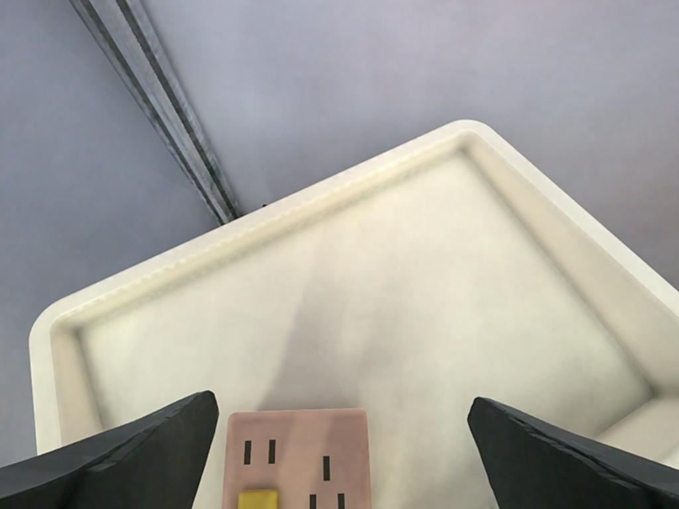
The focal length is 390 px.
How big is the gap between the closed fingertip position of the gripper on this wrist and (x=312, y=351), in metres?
0.079

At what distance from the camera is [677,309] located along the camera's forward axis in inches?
6.44

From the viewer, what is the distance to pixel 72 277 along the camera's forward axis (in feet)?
0.982

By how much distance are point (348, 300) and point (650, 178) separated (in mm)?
253

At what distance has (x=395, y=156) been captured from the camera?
0.224m

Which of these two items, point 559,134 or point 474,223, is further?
point 559,134

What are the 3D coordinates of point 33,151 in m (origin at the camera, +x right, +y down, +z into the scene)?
(-0.191, -0.064, 0.242)

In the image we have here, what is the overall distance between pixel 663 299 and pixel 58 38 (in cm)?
35.5

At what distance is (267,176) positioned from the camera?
0.435m

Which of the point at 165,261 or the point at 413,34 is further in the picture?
the point at 413,34

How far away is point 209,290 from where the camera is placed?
21.1 cm

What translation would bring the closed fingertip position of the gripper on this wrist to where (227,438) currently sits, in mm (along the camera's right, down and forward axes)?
(-44, 27, 25)

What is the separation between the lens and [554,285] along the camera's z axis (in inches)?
8.29

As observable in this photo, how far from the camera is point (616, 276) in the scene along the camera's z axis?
0.181m

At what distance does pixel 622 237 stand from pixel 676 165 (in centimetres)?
10.7

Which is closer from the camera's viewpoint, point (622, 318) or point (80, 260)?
point (622, 318)

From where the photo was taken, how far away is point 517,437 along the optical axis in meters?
0.096

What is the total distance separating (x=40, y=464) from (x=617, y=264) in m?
0.213

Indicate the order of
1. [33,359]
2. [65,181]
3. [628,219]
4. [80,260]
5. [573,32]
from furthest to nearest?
[628,219] > [80,260] > [65,181] > [573,32] > [33,359]

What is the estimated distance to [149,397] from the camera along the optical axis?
0.190 m

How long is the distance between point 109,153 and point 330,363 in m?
0.246

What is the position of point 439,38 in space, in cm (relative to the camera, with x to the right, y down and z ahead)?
(6.0, -12.9, 23.2)

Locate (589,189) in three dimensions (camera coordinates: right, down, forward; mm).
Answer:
(204, -53, 316)

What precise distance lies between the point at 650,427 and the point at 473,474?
0.076 m

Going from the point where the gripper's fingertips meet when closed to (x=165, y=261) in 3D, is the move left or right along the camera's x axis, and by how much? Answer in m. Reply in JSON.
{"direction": "left", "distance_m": 0.091}

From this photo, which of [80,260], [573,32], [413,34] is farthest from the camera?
[80,260]

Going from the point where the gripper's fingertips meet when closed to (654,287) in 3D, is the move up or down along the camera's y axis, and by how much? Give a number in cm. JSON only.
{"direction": "up", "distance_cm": 2.8}
